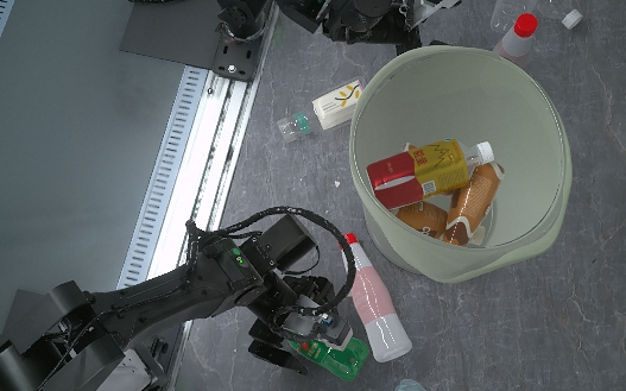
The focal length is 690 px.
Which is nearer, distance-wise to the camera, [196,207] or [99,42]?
[196,207]

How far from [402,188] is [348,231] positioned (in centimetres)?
15.4

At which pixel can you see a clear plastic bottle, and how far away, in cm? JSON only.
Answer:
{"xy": [322, 118], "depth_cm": 109.5}

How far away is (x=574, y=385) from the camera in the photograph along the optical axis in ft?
3.354

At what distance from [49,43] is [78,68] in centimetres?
7.4

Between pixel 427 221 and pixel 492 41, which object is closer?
pixel 427 221

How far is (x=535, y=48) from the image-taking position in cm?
117.7

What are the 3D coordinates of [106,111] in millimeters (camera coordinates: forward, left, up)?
(1160, 347, 142)

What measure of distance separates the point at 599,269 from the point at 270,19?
687mm

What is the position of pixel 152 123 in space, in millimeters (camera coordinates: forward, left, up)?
(1151, 268, 121)

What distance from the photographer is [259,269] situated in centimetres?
86.5

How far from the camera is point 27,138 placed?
115.0 cm

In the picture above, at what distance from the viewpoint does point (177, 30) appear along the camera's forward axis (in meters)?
1.195

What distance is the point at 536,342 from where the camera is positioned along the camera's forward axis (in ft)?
3.415

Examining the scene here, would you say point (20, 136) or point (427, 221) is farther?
point (20, 136)

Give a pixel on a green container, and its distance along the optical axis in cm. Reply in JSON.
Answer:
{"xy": [462, 79], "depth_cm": 92.4}

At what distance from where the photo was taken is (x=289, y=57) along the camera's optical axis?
118.6cm

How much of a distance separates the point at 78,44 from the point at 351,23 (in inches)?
20.63

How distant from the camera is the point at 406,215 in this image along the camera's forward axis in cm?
102.8
